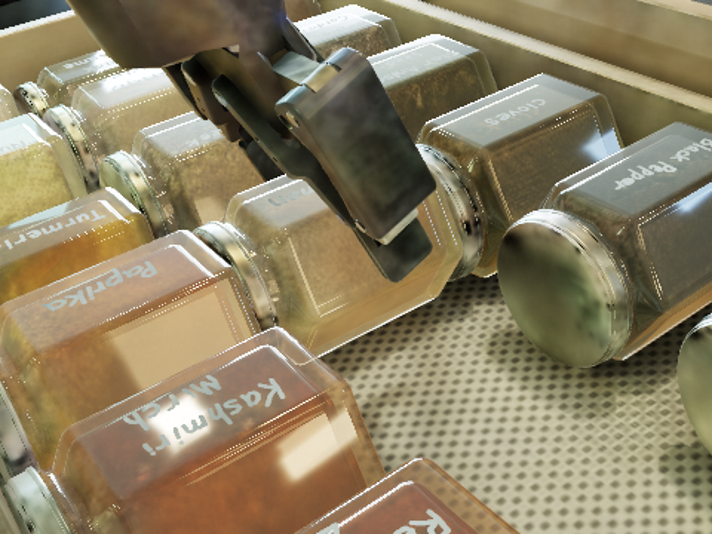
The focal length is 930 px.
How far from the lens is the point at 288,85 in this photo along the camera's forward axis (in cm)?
28.7

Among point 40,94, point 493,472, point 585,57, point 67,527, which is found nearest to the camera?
point 67,527

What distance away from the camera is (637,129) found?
429 mm

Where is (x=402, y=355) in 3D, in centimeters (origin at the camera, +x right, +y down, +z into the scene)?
(2.0, 3.7, 39.7)

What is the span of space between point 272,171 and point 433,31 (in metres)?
0.17

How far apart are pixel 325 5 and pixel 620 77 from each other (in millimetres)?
238

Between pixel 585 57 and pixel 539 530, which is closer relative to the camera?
pixel 539 530

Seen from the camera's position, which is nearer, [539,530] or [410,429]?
[539,530]

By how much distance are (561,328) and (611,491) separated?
0.07 m

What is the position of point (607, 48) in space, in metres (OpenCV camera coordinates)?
(0.119, -0.104, 0.445)

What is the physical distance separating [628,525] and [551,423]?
5.3 centimetres

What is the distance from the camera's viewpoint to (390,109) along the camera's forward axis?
28.2cm

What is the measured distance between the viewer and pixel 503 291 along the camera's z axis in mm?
389

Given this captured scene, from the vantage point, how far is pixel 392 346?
1.320 ft

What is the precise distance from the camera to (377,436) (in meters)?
0.36

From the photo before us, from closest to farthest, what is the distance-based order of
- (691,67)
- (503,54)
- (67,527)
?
(67,527), (691,67), (503,54)

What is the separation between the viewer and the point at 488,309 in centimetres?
41.8

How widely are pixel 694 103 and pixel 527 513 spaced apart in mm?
194

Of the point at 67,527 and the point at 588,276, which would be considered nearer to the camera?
the point at 67,527

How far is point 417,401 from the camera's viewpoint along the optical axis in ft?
1.22

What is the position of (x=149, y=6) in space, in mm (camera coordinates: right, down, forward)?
(-60, -76, 271)

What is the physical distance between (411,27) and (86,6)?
0.952 ft

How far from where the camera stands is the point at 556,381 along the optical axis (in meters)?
0.38
